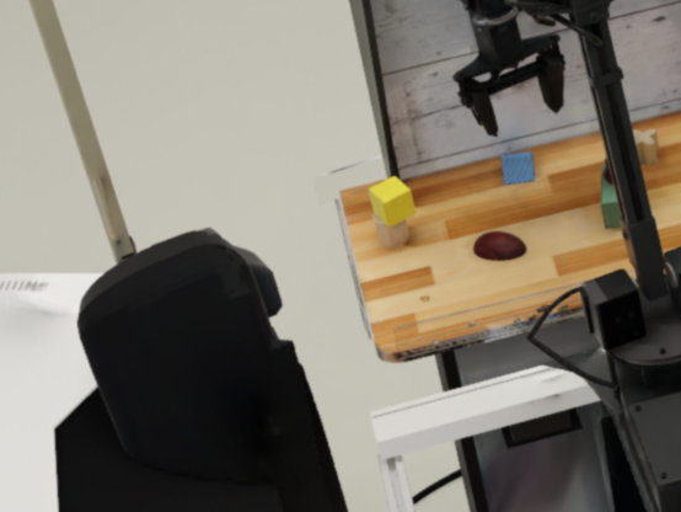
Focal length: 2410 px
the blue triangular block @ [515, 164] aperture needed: 0.03 m
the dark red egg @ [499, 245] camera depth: 2.17 m
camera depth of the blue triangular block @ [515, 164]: 2.26 m
